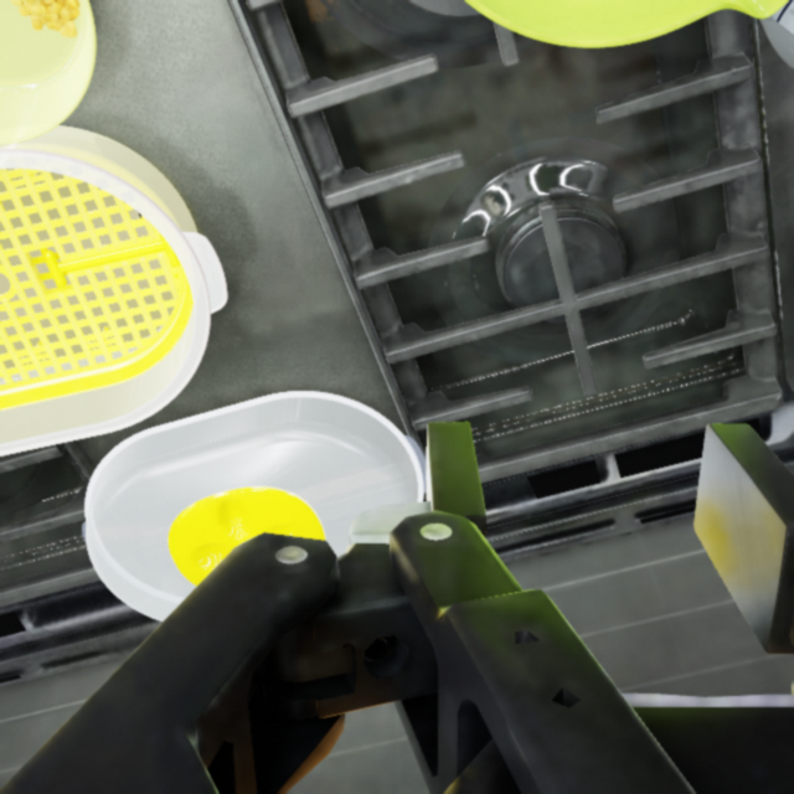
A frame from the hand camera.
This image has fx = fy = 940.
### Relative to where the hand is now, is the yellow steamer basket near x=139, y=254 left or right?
Left

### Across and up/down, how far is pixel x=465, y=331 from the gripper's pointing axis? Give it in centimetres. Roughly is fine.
Right 1 cm, then down 10 cm

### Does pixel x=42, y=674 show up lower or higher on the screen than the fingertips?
Lower

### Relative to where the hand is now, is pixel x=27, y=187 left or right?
Left

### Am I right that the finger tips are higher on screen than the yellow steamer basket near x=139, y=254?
No

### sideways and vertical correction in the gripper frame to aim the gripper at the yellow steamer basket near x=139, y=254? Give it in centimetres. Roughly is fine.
Left 19 cm, then down 4 cm

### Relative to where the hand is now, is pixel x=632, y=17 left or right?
Right

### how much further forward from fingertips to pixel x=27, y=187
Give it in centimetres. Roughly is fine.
37 cm

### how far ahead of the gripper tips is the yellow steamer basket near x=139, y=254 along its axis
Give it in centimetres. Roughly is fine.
39 cm

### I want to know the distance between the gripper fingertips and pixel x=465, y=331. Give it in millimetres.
436 mm

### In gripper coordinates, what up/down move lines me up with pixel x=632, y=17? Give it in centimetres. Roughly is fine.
Up 8 cm

